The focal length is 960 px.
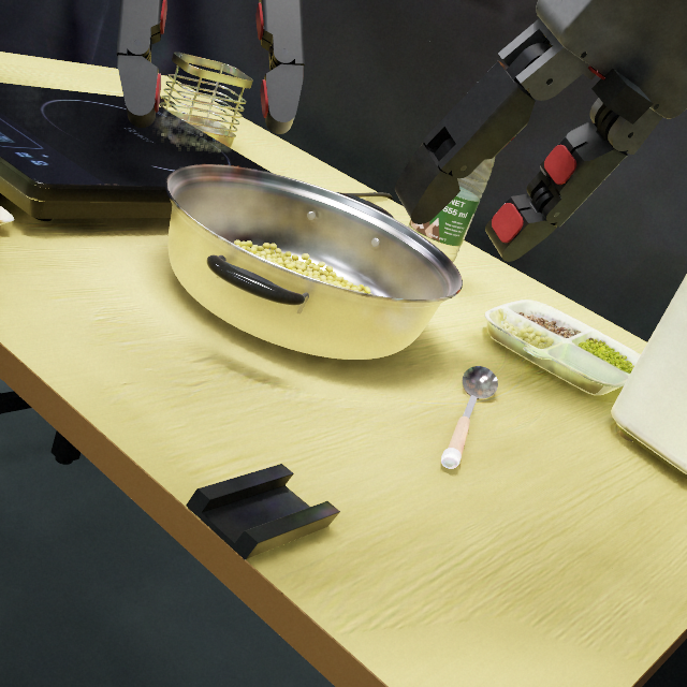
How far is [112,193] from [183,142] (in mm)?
230

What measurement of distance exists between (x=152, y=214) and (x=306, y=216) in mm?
154

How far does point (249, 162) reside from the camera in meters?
1.10

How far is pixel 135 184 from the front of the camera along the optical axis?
887mm

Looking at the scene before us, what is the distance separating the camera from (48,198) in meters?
0.82

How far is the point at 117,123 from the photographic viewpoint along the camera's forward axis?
1051 millimetres

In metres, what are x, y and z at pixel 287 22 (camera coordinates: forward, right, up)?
(0.875, -0.051, 0.293)

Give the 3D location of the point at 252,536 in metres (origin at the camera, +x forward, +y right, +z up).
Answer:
(0.528, -0.050, -0.106)

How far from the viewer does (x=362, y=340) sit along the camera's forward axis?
781mm

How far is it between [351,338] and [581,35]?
0.952ft

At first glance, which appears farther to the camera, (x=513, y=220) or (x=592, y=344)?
(x=592, y=344)

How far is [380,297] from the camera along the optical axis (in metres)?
0.75

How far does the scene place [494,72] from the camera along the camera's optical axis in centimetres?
76.3

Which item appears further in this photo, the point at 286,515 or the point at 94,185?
the point at 94,185

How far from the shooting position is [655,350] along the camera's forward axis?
33.11 inches

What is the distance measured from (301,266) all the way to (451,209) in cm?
18.5

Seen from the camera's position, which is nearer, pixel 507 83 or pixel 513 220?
pixel 507 83
